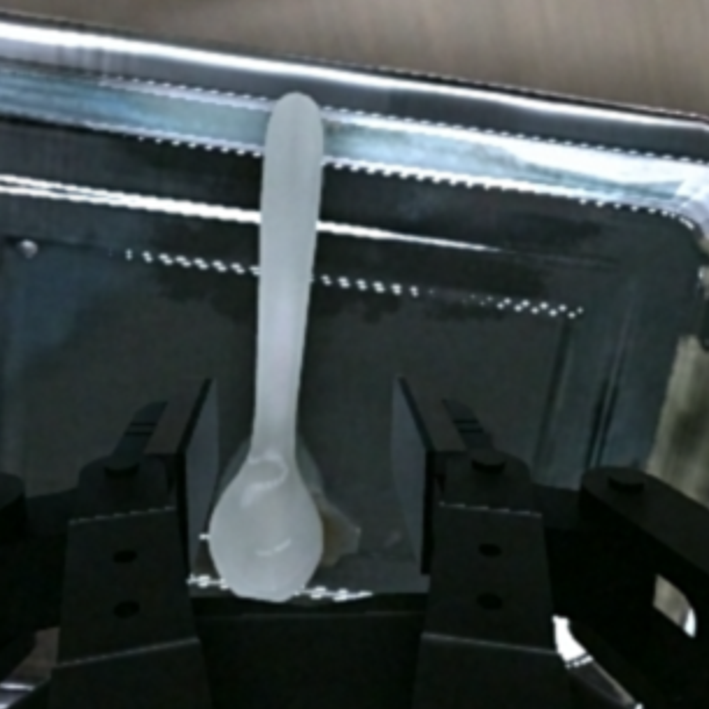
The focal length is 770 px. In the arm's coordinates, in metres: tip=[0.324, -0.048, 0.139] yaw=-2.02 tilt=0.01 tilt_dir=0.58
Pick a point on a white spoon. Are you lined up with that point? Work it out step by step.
White spoon: pixel (259, 545)
Where the gripper would land: (306, 342)
Error right in the picture ≈ -0.012 m
Error up in the picture ≈ -0.050 m
Picture right, in the arm's axes = (cos(yaw), sin(yaw)) = (cos(-2.02), sin(-2.02)) = (-0.434, -0.901)
Picture up, in the arm's axes = (-sin(yaw), cos(yaw)) = (0.901, -0.434)
Move = error right × picture right + error up × picture up = -0.012 × (-0.434, -0.901) + (-0.050) × (0.901, -0.434) = (-0.040, 0.033) m
Target = tip + move = (0.324, -0.048) + (-0.040, 0.033) = (0.284, -0.015) m
Length of the move = √((-0.040)² + 0.033²) = 0.052 m
Lined up (within 0.02 m)? 0.052 ≥ 0.02, so no
